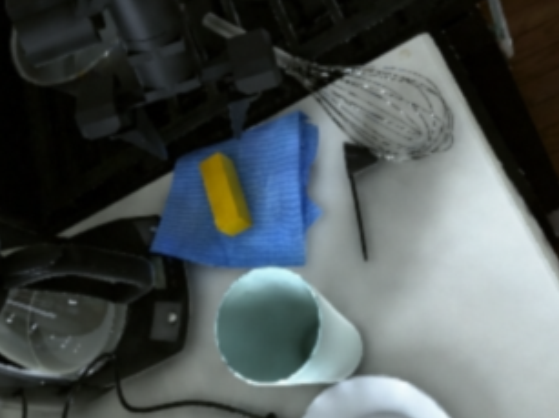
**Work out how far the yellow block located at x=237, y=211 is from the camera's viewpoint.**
69.4 cm

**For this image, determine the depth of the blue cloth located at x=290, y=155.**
70.6 cm

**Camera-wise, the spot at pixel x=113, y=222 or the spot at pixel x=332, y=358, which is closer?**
the spot at pixel x=332, y=358

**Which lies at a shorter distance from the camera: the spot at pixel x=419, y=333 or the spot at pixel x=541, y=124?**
the spot at pixel x=419, y=333

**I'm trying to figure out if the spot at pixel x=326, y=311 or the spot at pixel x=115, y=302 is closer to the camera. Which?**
the spot at pixel x=326, y=311

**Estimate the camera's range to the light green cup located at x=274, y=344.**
61.7 cm

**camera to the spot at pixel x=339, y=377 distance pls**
61.1 cm

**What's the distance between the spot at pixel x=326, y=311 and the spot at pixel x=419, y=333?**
11.7 cm

